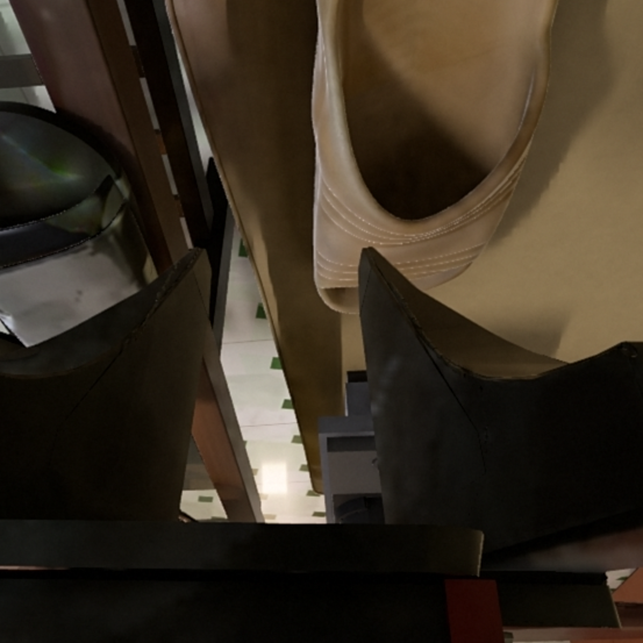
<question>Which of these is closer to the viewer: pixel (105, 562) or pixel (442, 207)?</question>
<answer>pixel (105, 562)</answer>
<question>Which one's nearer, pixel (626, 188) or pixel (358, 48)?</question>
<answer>pixel (358, 48)</answer>
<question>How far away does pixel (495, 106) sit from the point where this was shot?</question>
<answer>27.0 centimetres</answer>
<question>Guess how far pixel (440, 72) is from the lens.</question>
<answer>26.0 centimetres</answer>
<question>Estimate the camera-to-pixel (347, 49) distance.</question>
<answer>24.1 centimetres</answer>
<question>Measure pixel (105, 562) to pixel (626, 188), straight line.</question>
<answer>39.7 centimetres</answer>
